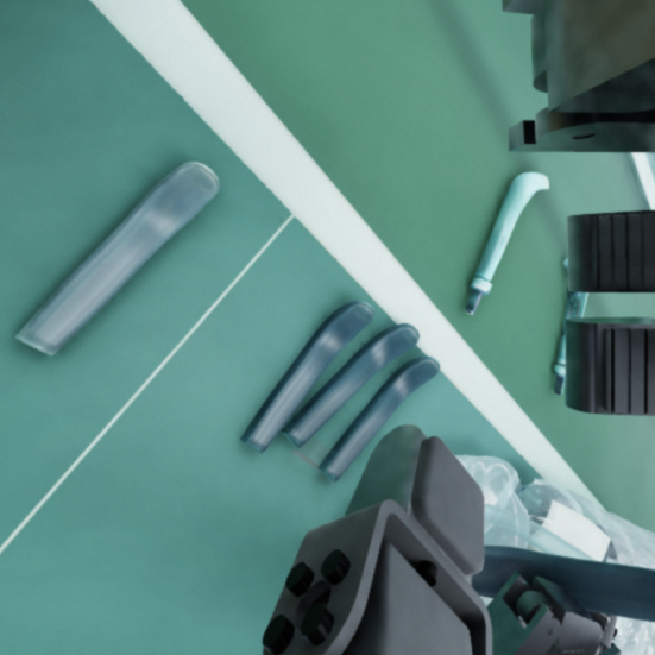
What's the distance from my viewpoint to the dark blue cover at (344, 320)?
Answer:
Roughly 335 mm from the viewpoint.
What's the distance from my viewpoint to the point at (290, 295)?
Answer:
Roughly 329 mm from the viewpoint.
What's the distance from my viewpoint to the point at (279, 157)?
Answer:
Roughly 301 mm from the viewpoint.
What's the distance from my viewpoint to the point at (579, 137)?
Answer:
Roughly 52 mm from the viewpoint.
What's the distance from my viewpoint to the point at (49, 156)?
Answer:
Roughly 246 mm from the viewpoint.
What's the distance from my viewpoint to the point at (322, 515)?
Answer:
Roughly 385 mm from the viewpoint.
